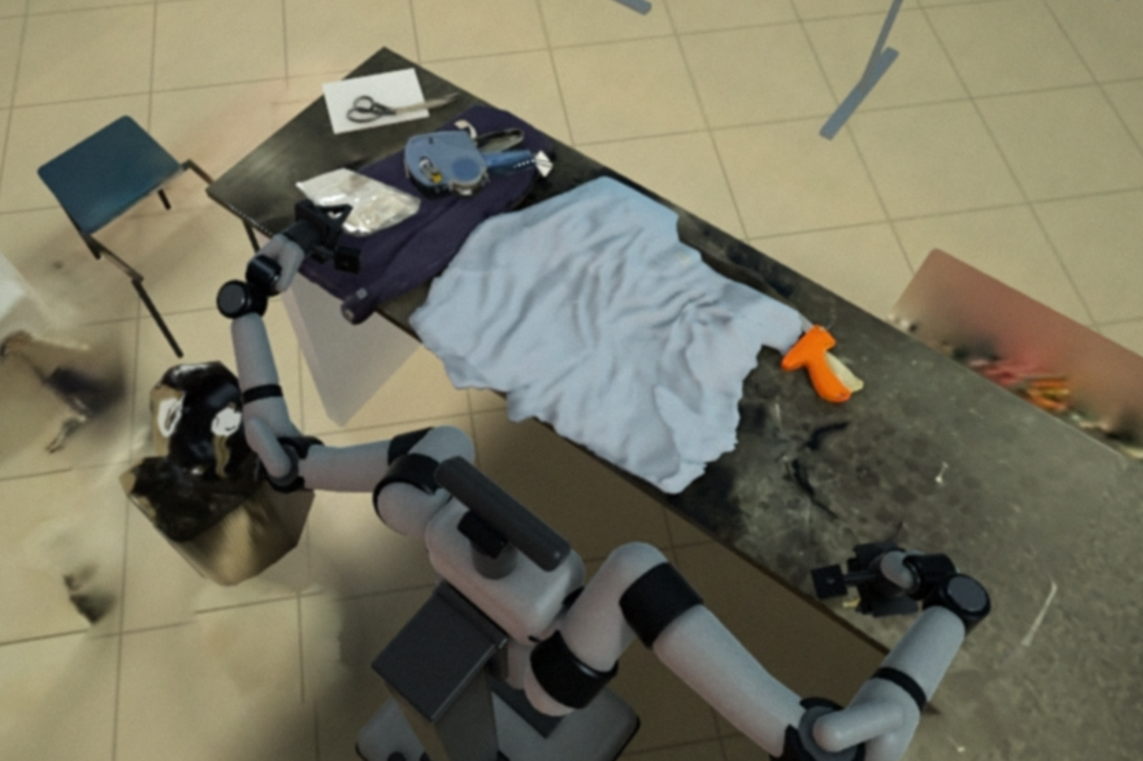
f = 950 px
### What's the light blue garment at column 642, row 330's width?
57 cm.

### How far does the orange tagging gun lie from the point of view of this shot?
165 cm.

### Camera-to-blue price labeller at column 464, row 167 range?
179 cm.

